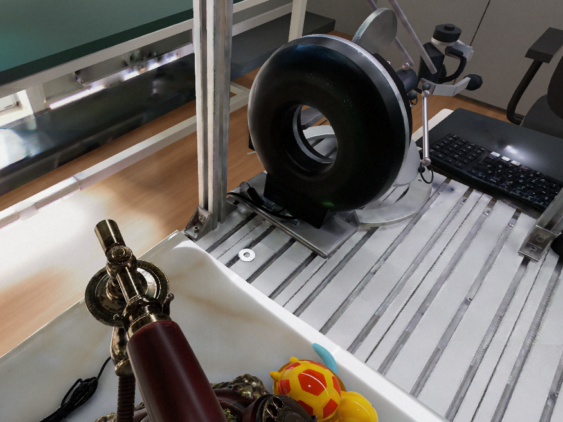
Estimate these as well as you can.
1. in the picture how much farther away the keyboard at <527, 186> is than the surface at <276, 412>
42.3cm
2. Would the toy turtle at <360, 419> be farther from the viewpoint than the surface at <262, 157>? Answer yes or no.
no
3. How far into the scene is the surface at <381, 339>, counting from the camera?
53.2cm
